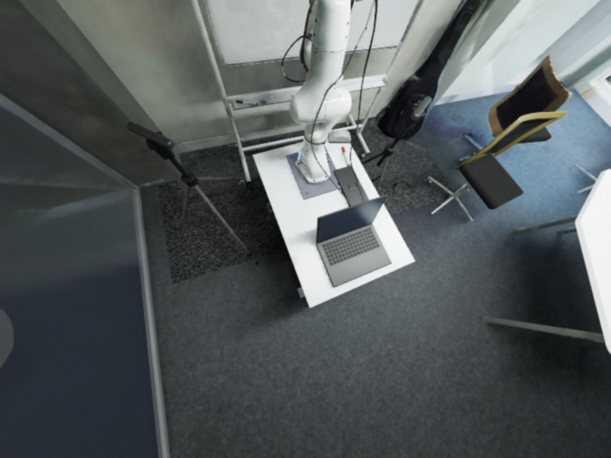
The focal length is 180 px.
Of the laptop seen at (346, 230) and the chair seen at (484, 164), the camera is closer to the laptop.
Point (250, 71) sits 137 cm from the camera.
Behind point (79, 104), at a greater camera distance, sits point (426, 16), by 44 cm.
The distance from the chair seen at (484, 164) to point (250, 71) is 204 cm.
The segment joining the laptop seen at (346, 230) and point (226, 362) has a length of 132 cm.
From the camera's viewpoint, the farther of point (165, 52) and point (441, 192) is point (441, 192).
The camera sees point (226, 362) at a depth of 135 cm.
